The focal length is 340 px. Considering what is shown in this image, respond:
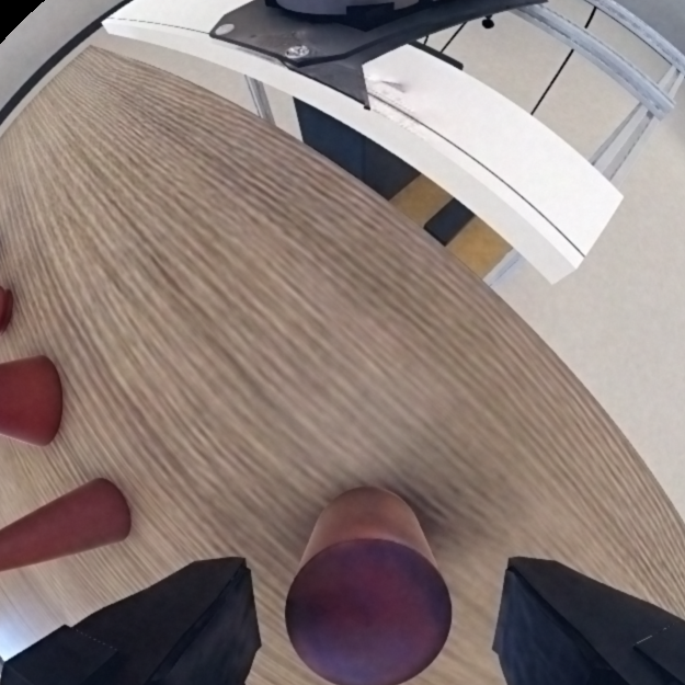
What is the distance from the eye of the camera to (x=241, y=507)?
0.092 meters

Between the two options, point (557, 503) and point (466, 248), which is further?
point (466, 248)

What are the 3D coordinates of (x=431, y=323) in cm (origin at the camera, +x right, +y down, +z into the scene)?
(2.6, -0.6, 9.8)

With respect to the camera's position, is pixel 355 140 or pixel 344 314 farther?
pixel 355 140

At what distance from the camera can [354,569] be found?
0.052m

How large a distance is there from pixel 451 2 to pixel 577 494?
11.06 inches

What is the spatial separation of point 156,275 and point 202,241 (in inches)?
0.81

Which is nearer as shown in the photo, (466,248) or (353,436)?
(353,436)

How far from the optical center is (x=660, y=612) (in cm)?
2.1

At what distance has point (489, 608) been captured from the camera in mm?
80

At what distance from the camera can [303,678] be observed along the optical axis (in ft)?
0.260

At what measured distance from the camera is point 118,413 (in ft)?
0.329

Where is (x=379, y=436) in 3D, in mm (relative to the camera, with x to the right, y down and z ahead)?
(10, 27, 93)

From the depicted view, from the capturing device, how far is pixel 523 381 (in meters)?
0.093

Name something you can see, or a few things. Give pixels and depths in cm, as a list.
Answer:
- dark red cylinder (368, 640): 4.9 cm
- red cone (91, 510): 7.8 cm

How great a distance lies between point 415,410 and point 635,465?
0.088 m

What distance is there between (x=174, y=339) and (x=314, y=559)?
8.1 cm

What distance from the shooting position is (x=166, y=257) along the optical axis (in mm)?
108
